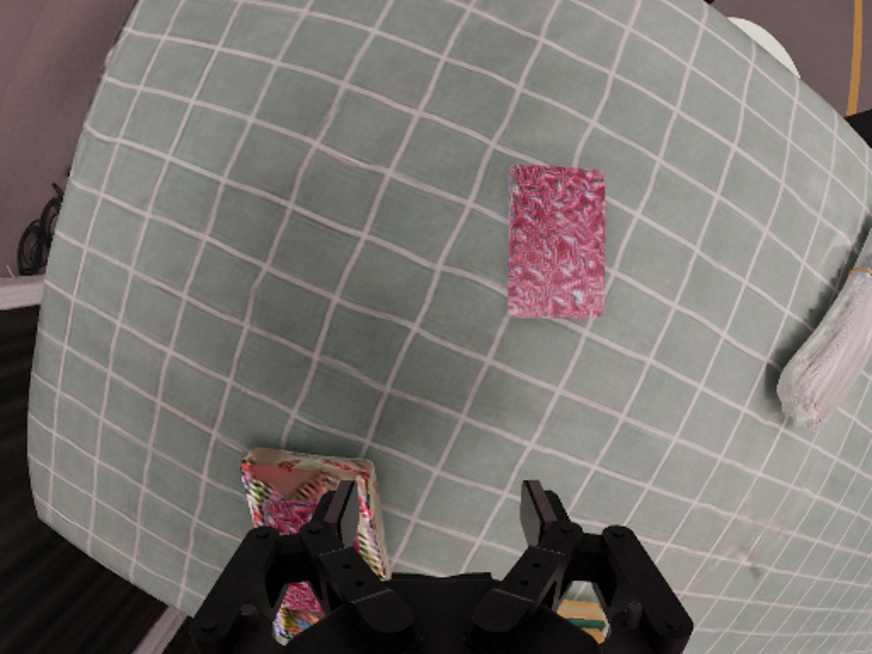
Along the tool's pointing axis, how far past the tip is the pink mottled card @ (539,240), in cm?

Along the tool axis, the pink mottled card @ (539,240) sits beyond the tool tip by 7.0 centimeters.

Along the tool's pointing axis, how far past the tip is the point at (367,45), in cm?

Along the tool axis, the point at (367,45) sits beyond the tool tip by 6.8 centimeters.

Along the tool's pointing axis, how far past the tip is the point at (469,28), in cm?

Along the tool axis, the point at (469,28) sits beyond the tool tip by 7.0 centimeters.

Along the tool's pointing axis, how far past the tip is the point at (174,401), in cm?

Along the tool axis, the point at (174,401) sits beyond the tool tip by 7.1 centimeters.

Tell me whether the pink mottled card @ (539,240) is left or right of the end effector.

Relative to the gripper, the pink mottled card @ (539,240) is on the right.

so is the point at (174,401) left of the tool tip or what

yep

